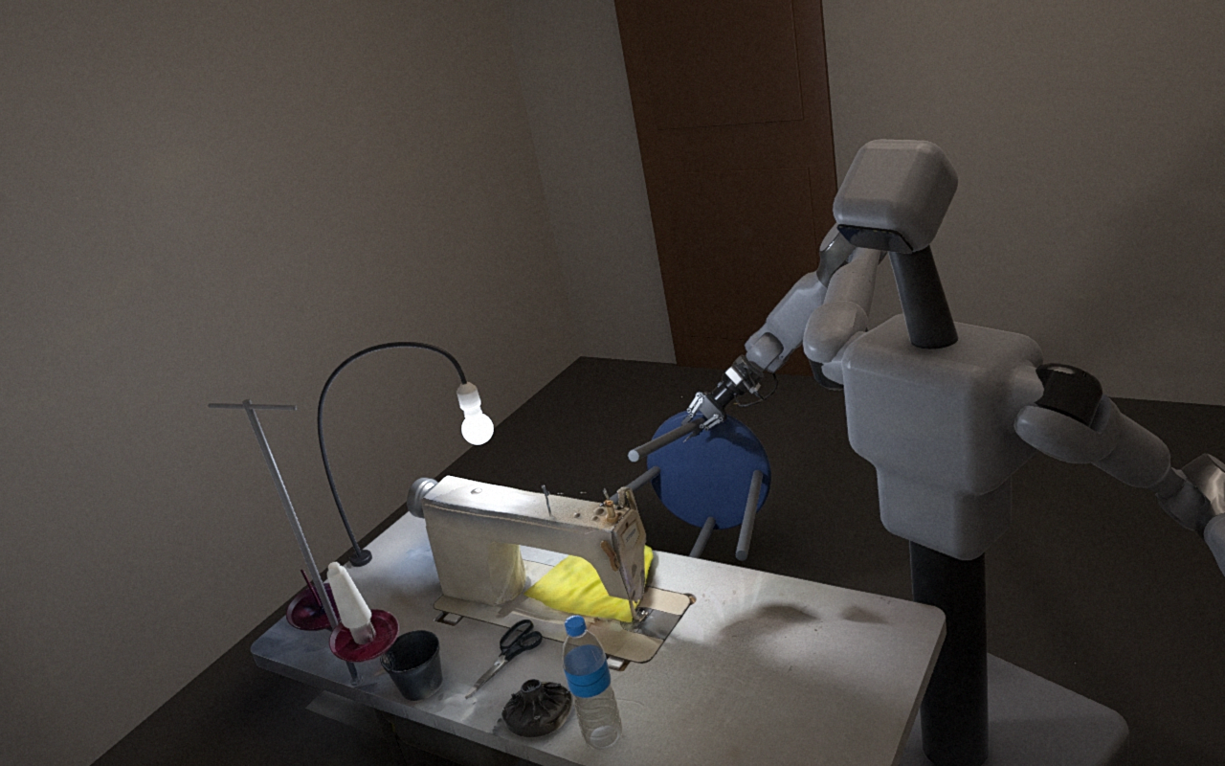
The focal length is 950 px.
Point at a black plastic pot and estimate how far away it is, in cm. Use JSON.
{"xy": [420, 657], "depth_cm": 168.1}
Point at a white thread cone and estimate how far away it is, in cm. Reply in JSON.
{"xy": [358, 619], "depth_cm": 156.3}
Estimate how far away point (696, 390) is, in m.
4.196
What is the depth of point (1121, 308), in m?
3.359
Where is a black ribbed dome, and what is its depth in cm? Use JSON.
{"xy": [525, 720], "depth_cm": 149.7}
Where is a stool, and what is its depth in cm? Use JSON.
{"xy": [686, 483], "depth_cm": 242.9}
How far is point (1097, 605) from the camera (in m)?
2.593
